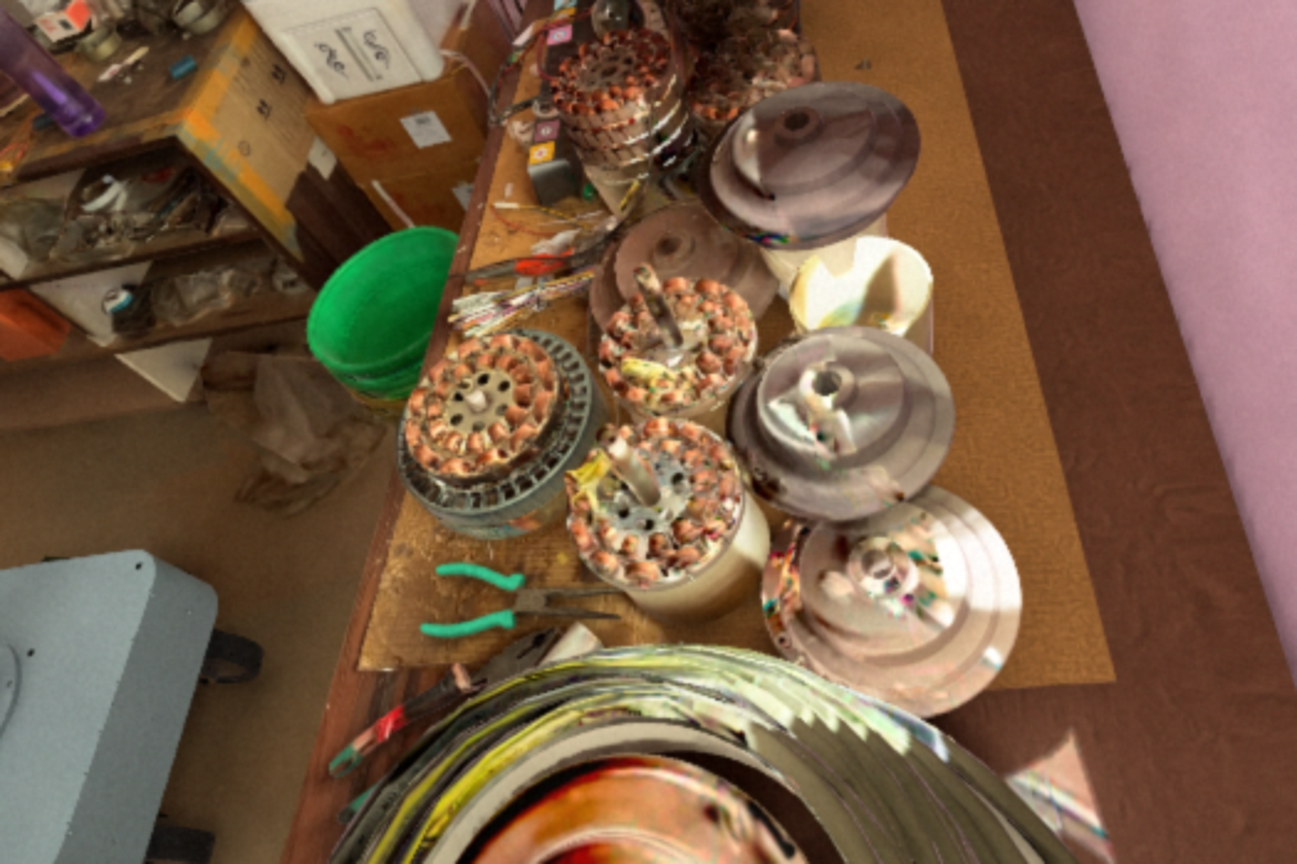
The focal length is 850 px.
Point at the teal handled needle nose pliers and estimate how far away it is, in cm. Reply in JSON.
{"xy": [523, 600], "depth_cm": 65.2}
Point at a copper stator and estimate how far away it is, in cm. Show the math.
Position in the image: (681, 479)
Opposite edges: (567, 508), (744, 499)
Size in the image = √((744 - 567)² + (508 - 499)²) = 177 px
True size ≈ 12.1 cm
Distance = focal length · true size / size in the image = 850 · 12.1 / 177 = 58.1 cm
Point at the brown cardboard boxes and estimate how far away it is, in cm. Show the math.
Position in the image: (417, 142)
Opposite edges: (346, 172), (507, 40)
Size in the image = √((507 - 346)² + (172 - 40)²) = 208 px
True size ≈ 42.1 cm
Distance = focal length · true size / size in the image = 850 · 42.1 / 208 = 172.0 cm
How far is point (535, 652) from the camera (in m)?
0.624
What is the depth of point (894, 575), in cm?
49.3
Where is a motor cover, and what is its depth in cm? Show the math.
Position in the image: (766, 162)
Opposite edges: (700, 202), (917, 130)
Size in the image = √((917 - 700)² + (202 - 130)²) = 229 px
True size ≈ 16.7 cm
Distance = focal length · true size / size in the image = 850 · 16.7 / 229 = 62.0 cm
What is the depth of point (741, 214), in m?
0.628
